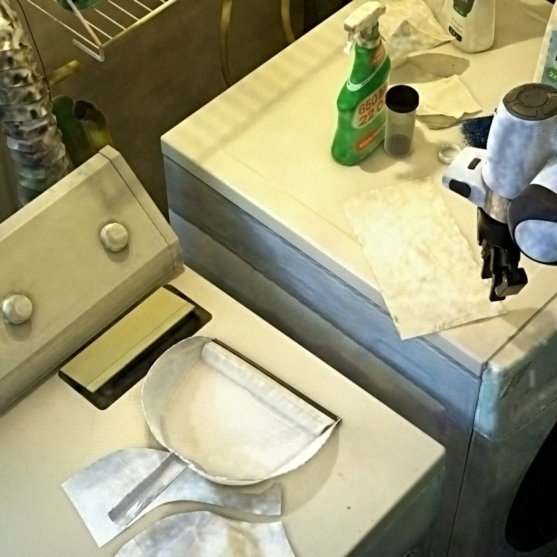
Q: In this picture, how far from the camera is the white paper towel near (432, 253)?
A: 1.93 m
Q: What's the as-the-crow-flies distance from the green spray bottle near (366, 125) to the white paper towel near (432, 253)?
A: 0.23 m
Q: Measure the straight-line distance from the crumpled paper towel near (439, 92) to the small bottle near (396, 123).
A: 0.18 m
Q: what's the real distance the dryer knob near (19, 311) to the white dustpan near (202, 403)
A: 0.28 m
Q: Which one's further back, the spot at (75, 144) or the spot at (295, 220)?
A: the spot at (75, 144)
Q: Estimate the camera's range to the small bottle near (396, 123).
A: 2.01 m
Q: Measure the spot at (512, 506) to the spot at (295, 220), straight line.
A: 0.57 m
